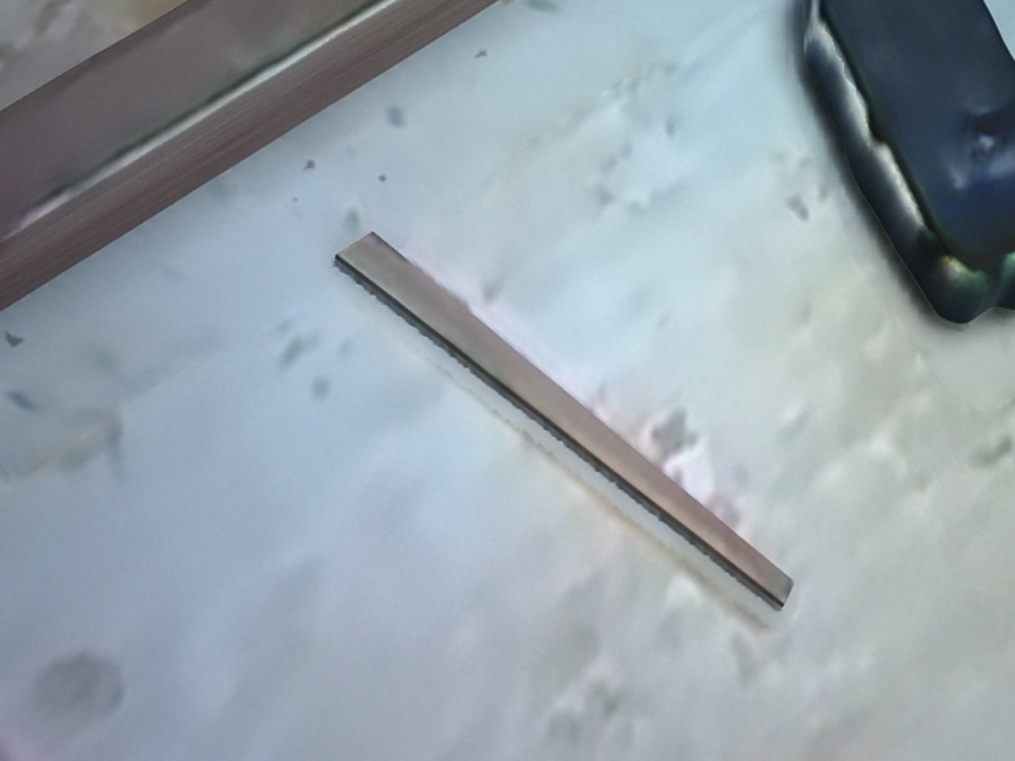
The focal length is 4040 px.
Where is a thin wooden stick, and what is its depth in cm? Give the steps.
Position in the image: (613, 452)
Edge pixels: (352, 243), (792, 587)
Apparent size = √((792 - 352)² + (587 - 243)²) = 559 px
Real size ≈ 15.7 cm
Depth = focal length × real size / apparent size = 4040 × 15.7 / 559 = 113.5 cm
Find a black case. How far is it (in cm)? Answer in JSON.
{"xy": [959, 215], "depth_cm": 117.2}
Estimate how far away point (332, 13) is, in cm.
111.9
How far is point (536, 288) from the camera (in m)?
1.150
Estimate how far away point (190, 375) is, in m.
1.111
